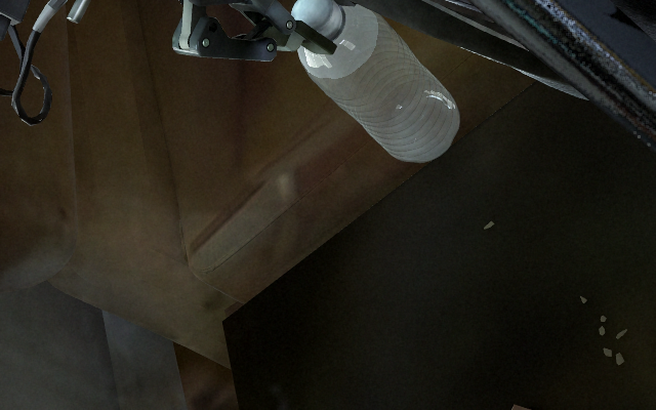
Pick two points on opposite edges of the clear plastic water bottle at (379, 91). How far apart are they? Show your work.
Actual span ≈ 5.9 cm
Edge pixels: (352, 117), (416, 57)
Apparent span = √((416 − 352)² + (117 − 57)²) = 88 px
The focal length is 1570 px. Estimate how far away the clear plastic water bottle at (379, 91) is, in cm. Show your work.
Depth = focal length × actual span ÷ apparent span = 1570 × 5.9 ÷ 88 = 105.3 cm
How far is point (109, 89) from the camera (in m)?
1.990
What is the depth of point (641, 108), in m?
0.452
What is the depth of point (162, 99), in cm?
202.7
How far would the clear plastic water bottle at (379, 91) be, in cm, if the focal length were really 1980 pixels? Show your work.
Depth = focal length × actual span ÷ apparent span = 1980 × 5.9 ÷ 88 = 132.8 cm
